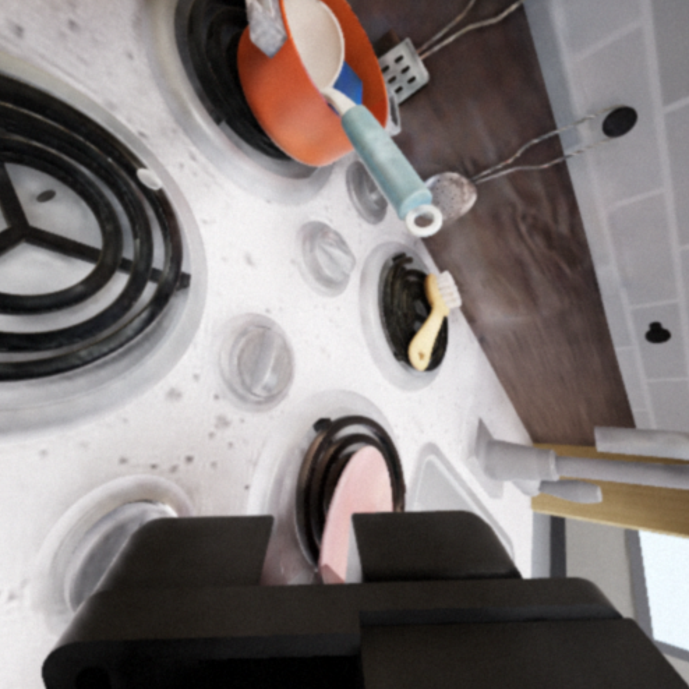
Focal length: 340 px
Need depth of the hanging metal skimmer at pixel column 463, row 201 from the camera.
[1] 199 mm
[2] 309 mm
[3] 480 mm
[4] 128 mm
2
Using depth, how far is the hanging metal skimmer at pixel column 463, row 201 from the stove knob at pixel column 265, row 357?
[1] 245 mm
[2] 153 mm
1
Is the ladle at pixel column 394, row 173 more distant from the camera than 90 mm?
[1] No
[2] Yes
2
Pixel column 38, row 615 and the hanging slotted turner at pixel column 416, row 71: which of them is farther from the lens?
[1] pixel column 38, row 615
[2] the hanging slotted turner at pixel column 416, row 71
2
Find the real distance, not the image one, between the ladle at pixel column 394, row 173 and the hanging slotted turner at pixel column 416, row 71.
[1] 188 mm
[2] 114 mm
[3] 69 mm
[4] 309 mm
1
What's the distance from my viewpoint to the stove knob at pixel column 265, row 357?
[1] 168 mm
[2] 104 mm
1
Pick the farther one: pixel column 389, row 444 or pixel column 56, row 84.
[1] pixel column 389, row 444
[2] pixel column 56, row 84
1
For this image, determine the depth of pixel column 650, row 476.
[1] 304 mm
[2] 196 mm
1
